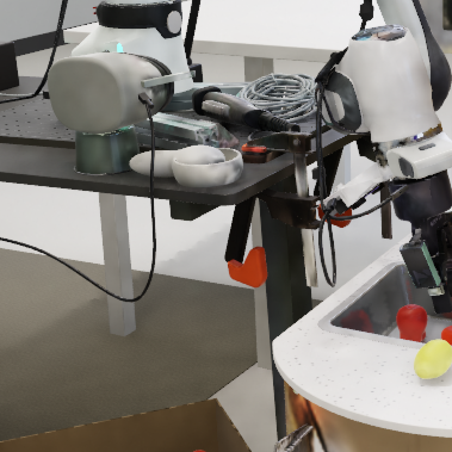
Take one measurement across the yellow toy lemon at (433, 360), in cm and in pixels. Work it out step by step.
Physical size ≈ 4.2 cm
Opposite edges: (433, 340), (433, 378)
Apparent size = 378 − 340 = 38 px
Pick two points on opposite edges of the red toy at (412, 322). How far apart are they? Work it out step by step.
Physical size ≈ 3.9 cm
Opposite edges: (396, 320), (426, 324)
Apparent size = √((426 − 396)² + (324 − 320)²) = 30 px
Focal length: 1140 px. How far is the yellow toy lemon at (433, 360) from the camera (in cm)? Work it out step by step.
Distance = focal length × physical size / apparent size = 1140 × 4.2 / 38 = 126.0 cm
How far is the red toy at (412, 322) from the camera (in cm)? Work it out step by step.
Distance = focal length × physical size / apparent size = 1140 × 3.9 / 30 = 148.2 cm
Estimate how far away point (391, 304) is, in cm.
152.2
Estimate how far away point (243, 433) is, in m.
2.249
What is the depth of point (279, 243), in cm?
173.0
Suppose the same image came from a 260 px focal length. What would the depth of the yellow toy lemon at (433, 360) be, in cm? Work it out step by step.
Distance = focal length × physical size / apparent size = 260 × 4.2 / 38 = 28.7 cm
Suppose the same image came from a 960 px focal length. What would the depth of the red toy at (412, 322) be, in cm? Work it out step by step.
Distance = focal length × physical size / apparent size = 960 × 3.9 / 30 = 124.8 cm
